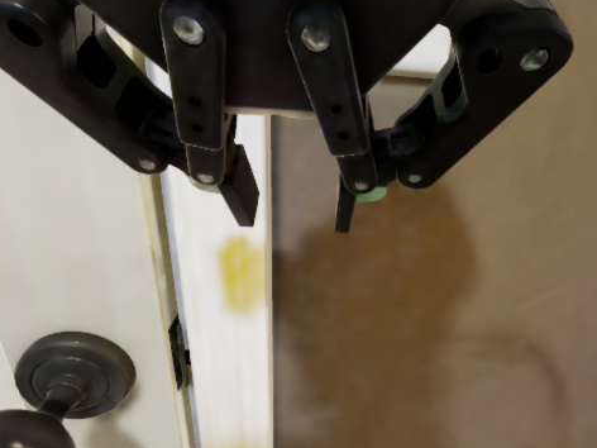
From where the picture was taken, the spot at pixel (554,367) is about 26 cm away.
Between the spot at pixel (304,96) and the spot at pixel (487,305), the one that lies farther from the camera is the spot at pixel (487,305).
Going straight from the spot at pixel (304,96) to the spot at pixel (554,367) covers 34 cm.
